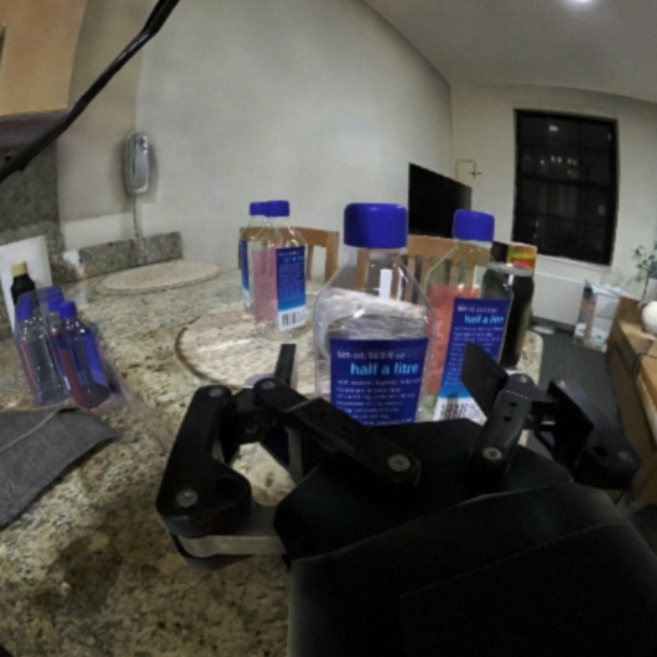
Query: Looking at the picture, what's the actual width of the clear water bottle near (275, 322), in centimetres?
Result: About 6.7 centimeters.
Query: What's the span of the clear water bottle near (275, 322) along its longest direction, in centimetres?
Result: About 15.6 centimeters.
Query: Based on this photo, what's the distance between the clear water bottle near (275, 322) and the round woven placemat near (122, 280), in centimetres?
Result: About 65.5 centimeters.
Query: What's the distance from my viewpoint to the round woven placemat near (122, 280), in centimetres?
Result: About 81.0 centimeters.
